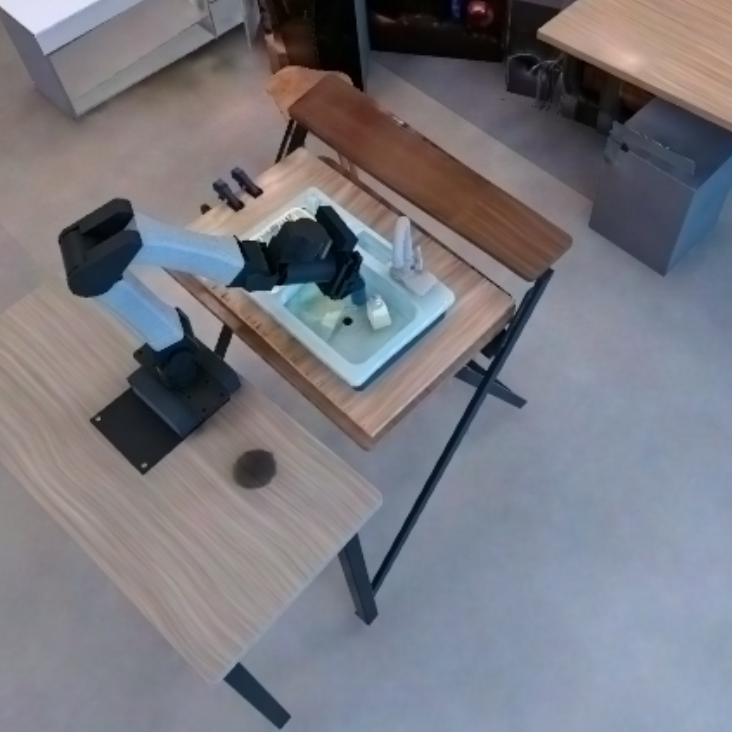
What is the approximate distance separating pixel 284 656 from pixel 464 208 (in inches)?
43.90

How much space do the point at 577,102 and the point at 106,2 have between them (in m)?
1.596

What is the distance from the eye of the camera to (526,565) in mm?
2062

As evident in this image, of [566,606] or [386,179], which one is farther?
[566,606]

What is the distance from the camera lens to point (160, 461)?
1.535 meters

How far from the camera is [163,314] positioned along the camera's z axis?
136.5 centimetres

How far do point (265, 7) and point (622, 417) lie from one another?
1.719 meters

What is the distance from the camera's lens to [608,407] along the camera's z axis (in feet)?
7.378

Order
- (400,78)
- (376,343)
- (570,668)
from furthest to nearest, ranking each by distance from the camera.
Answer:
1. (400,78)
2. (570,668)
3. (376,343)

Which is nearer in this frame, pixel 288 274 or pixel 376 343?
pixel 288 274

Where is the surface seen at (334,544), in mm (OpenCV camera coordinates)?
(-48, 292, 1432)

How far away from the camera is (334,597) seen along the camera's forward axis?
6.780 ft

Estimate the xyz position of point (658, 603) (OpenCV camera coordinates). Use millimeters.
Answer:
(696, 557, 1989)

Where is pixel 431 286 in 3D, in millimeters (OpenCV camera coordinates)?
(124, -150, 1537)

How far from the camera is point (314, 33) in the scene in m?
2.597

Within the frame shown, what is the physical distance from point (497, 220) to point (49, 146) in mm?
1939

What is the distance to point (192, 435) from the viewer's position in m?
1.555

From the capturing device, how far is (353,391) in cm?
154.0

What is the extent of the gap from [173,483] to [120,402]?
200mm

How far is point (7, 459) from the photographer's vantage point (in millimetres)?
1562

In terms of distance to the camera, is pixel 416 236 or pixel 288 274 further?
pixel 416 236

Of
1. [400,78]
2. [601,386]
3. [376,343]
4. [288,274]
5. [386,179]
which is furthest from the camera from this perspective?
[400,78]

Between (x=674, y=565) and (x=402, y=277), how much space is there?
1057mm
